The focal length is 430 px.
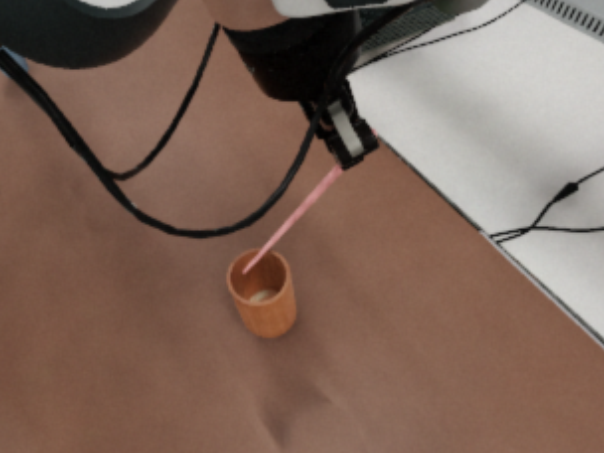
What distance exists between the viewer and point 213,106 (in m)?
0.880

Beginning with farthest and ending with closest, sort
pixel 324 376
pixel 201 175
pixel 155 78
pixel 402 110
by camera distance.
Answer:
pixel 155 78 > pixel 402 110 > pixel 201 175 > pixel 324 376

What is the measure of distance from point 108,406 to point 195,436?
14.0 centimetres

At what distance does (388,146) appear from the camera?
825 millimetres

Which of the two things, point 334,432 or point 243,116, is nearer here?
point 334,432

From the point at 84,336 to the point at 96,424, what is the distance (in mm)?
138

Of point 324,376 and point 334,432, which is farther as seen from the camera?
point 324,376

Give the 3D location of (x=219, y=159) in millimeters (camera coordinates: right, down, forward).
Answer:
(-163, -124, 804)

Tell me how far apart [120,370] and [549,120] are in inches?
31.78

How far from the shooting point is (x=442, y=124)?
0.836 m

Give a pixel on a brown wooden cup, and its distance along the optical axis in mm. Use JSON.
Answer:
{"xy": [265, 289], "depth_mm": 652}

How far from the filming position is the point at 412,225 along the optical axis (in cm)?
71.4

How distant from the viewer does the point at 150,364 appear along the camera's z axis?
1.974 ft

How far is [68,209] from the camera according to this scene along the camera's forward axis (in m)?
0.759

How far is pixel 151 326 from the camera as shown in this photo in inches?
24.92

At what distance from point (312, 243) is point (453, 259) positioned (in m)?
0.202

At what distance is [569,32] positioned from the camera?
0.936 metres

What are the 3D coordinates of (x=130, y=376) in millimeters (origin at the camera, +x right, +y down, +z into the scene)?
(-258, 223, 592)
